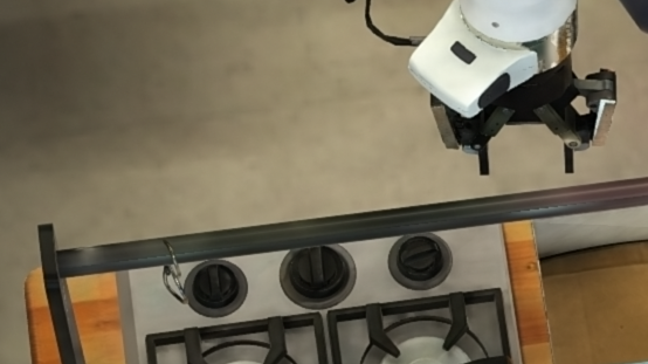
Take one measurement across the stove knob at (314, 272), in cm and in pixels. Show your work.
Physical size ≈ 4.4 cm
Edges: (289, 272), (345, 272)
Size in the image = 345 − 289 = 56 px
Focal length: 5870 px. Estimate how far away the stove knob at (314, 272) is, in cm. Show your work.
Depth = focal length × physical size / size in the image = 5870 × 4.4 / 56 = 461.2 cm
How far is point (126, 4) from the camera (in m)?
5.339
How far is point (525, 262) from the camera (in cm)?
458.8
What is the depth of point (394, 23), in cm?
533.1
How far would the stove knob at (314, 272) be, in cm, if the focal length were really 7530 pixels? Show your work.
Depth = focal length × physical size / size in the image = 7530 × 4.4 / 56 = 591.6 cm
